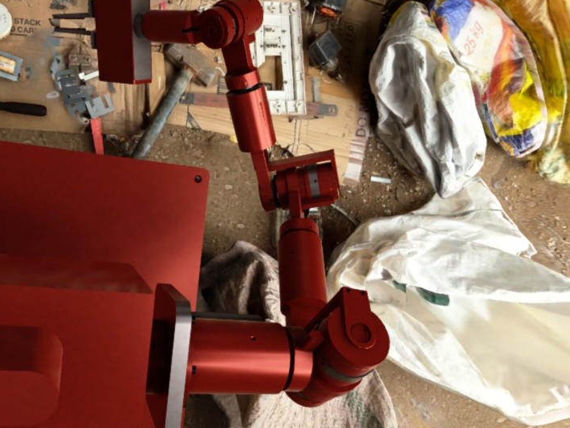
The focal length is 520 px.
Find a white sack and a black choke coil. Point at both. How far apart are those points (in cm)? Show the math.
White sack: pixel (421, 85), depth ≈ 103.7 cm
Black choke coil: pixel (332, 4), depth ≈ 109.8 cm
Gap in the image plane ≈ 25.2 cm
Depth gap = 109.8 - 103.7 = 6.1 cm
Straight-line distance = √(gap in the image plane² + depth gap²) = √(25.2² + 6.1²) = 25.9 cm
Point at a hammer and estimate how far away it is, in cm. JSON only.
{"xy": [197, 66], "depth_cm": 105.2}
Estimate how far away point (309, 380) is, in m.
0.59
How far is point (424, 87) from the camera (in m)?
1.04
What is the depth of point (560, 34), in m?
1.15
